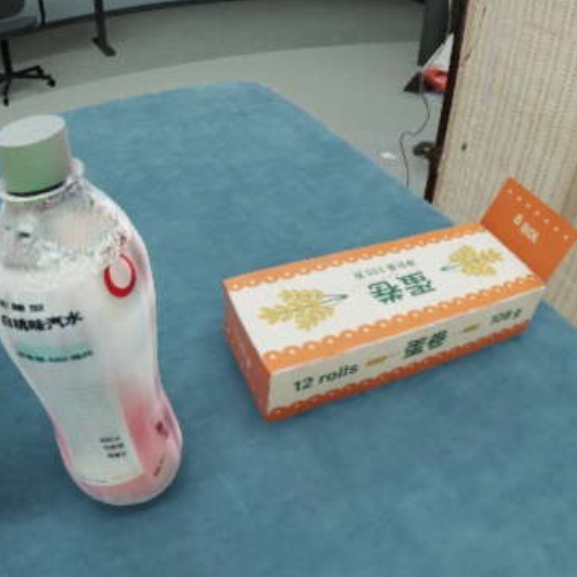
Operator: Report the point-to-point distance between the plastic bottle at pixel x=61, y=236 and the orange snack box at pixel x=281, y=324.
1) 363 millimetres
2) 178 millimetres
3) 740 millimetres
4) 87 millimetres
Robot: 2) 178 millimetres
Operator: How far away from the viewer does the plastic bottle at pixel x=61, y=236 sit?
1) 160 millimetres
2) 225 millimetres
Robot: 1) 160 millimetres
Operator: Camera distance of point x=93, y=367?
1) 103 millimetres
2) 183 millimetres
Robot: 2) 183 millimetres
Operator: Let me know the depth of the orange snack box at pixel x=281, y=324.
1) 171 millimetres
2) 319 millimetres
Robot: 2) 319 millimetres
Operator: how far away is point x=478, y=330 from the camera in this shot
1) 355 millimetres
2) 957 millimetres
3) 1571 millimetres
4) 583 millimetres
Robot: 1) 355 millimetres
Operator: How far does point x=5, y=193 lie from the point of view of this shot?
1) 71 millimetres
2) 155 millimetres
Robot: 2) 155 millimetres
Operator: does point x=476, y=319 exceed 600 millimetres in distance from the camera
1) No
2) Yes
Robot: 1) No
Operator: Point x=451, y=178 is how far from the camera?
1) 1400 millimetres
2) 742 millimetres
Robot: 1) 1400 millimetres
